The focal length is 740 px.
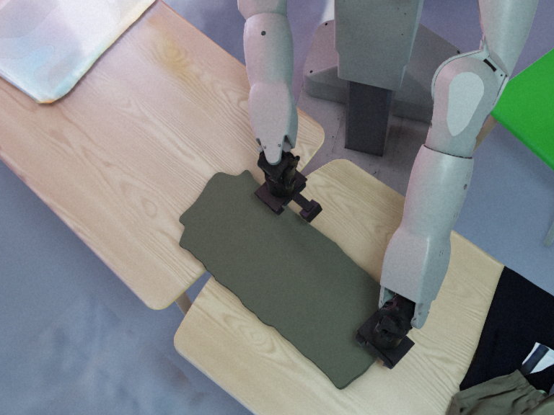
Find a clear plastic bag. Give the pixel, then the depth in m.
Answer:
(73, 32), 1.936 m

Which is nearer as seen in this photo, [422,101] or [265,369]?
[265,369]

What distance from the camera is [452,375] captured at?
157.5 centimetres

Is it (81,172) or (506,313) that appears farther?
(81,172)

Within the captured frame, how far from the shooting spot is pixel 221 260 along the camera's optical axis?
66.74 inches

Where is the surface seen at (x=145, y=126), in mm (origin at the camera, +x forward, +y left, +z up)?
(1835, 322, 199)

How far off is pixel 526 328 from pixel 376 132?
2.587 ft

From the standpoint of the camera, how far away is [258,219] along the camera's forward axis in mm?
1726

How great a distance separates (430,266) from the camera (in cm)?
132.1

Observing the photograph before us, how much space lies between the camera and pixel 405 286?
1.345 meters

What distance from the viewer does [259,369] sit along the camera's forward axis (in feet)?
5.281

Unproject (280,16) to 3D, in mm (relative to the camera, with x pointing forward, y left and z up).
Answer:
(1566, -7, 403)

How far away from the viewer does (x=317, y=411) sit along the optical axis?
1.568 m

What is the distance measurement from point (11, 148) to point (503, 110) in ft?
4.394

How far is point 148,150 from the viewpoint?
1.812m

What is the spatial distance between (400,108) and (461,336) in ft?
2.979

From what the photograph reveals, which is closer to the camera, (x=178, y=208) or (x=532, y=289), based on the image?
(x=532, y=289)

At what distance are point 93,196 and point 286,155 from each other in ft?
1.770
